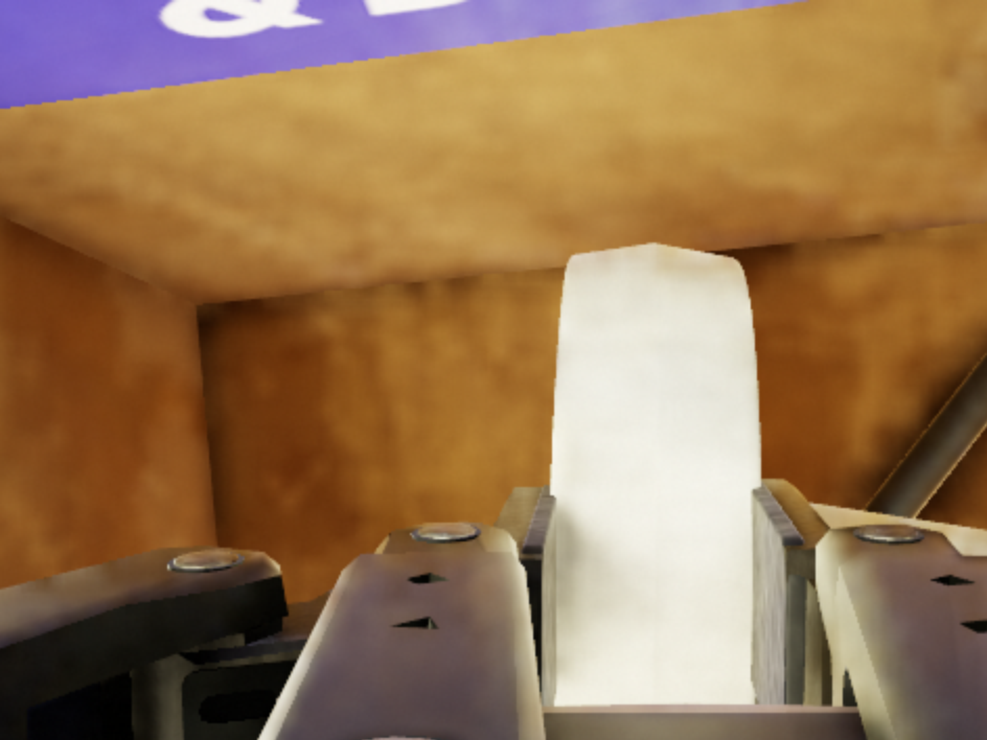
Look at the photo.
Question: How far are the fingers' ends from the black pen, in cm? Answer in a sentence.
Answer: The black pen lies roughly 14 cm from the fingertips.

